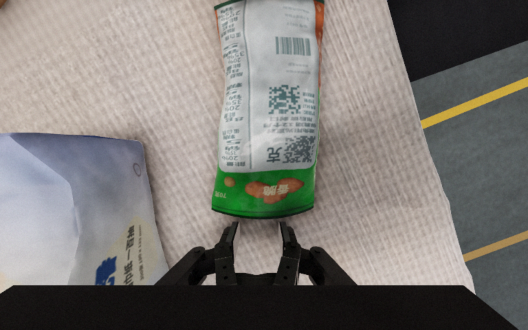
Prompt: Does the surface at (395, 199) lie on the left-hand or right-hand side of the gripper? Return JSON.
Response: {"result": "right"}

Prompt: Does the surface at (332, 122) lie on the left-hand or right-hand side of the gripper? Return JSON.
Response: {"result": "right"}

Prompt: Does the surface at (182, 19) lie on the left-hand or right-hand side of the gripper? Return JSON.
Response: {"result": "left"}

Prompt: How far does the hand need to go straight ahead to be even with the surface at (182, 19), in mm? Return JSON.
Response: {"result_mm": 22}

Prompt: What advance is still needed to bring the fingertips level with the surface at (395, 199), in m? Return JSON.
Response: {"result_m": 0.016}

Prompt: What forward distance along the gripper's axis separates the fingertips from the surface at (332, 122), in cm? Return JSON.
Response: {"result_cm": 1.9}

